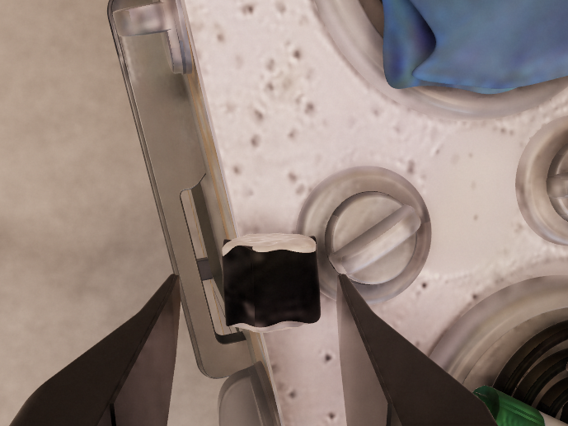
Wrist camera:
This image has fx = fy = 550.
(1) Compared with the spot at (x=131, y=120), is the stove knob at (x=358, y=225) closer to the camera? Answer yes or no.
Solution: yes
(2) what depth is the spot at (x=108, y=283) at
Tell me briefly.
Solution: It's about 78.2 cm away.
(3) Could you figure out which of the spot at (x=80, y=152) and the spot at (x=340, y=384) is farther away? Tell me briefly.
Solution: It's the spot at (x=80, y=152).
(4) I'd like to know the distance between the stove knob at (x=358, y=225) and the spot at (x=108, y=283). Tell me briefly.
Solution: 65.2 cm or so.
